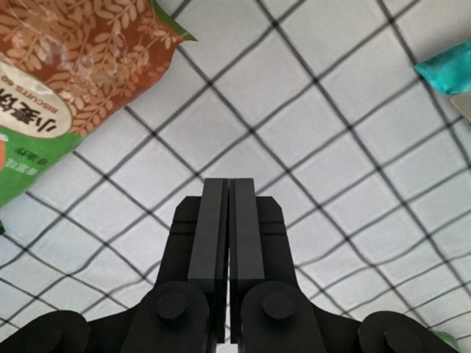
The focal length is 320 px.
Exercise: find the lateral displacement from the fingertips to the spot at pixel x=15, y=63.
Left by 10.3 centimetres
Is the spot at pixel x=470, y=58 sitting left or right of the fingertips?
Right
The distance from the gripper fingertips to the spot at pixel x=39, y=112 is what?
13.3 centimetres
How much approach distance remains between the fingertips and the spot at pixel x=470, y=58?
9.7 centimetres
